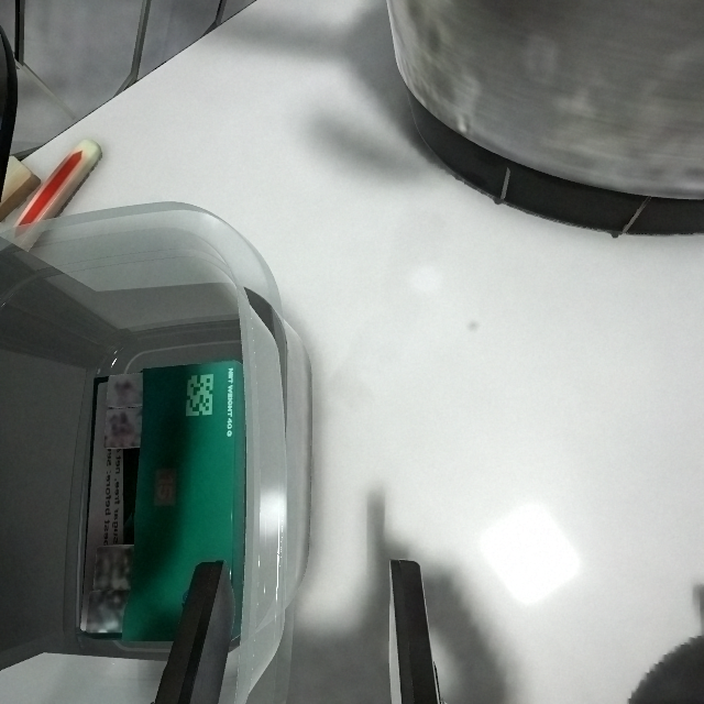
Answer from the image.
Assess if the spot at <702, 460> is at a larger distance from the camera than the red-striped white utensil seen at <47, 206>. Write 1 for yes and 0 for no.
0
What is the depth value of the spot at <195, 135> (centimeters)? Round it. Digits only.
29
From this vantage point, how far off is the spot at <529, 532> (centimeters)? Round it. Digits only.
20
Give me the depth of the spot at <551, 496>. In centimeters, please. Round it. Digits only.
20
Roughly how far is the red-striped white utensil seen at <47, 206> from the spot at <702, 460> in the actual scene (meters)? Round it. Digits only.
0.35
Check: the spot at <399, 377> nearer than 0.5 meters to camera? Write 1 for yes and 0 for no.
1
